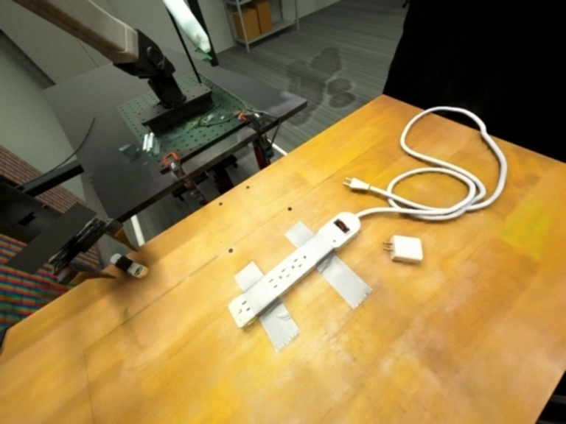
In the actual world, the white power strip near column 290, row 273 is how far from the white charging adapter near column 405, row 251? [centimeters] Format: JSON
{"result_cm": 20}
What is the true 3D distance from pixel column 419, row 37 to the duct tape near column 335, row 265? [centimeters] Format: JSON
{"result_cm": 64}
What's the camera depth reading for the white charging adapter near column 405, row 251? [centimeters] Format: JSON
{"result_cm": 34}
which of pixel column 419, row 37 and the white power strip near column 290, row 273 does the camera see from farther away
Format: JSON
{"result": "pixel column 419, row 37"}
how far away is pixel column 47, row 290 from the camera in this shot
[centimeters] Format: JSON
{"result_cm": 77}
